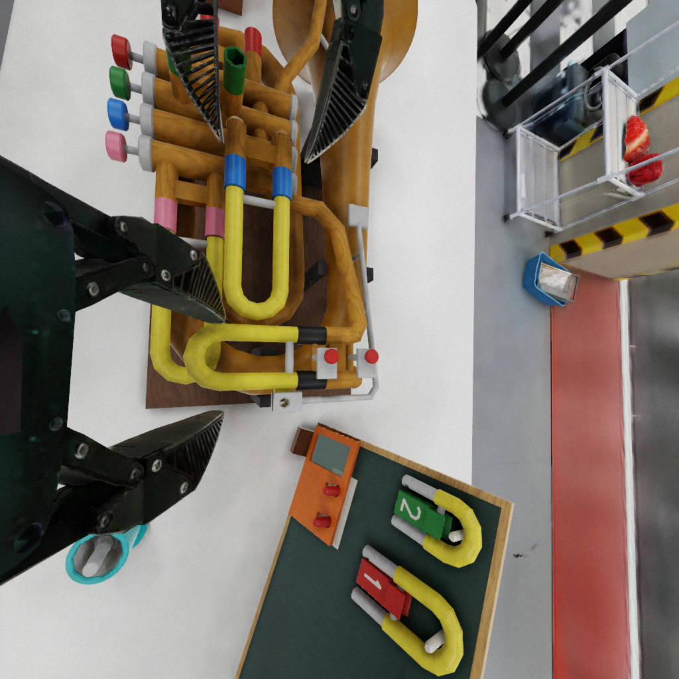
Q: As seen by the hand camera, should the hand move up or down to line up on the red tag at pixel (372, 575)?
A: down
Q: As seen by the hand camera, should the hand move up or down to line up on the orange panel at pixel (311, 501)?
A: down
Q: As seen by the hand camera, should the hand move up or down to line up on pixel (428, 618)?
A: down
Q: As seen by the hand camera, should the hand move up or down to line up on pixel (381, 559)?
A: down
Q: As seen by the hand camera, should the hand move up or down to line up on pixel (424, 582)?
A: down
Q: Sideways, where's the red tag at pixel (372, 575) compared to the fingertips?
A: 101 mm right
